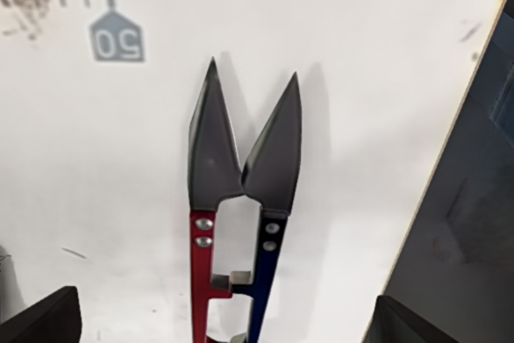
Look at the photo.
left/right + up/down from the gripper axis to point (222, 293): left 0.2 cm, down 1.7 cm
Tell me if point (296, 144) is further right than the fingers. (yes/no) yes
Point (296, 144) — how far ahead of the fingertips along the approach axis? 1.6 cm
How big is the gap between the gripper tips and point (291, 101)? 5.4 cm
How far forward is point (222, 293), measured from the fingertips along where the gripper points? 2.6 cm
